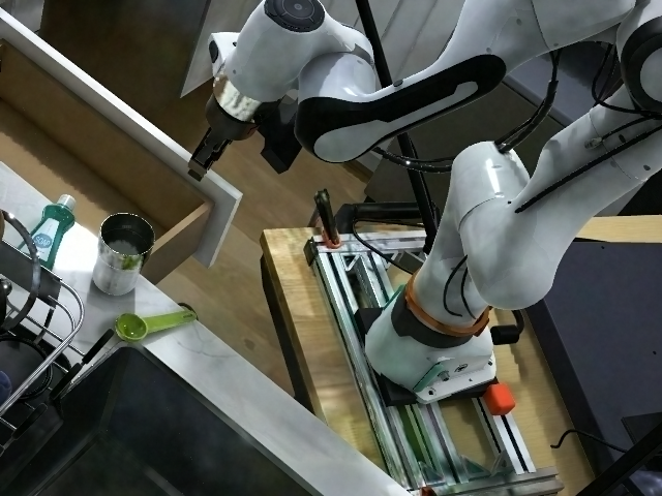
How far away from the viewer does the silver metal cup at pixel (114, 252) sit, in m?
1.19 meters.
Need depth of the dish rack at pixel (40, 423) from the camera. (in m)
1.12 meters.
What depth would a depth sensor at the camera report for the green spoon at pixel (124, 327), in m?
1.24 meters.
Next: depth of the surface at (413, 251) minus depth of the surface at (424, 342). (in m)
0.29 meters.
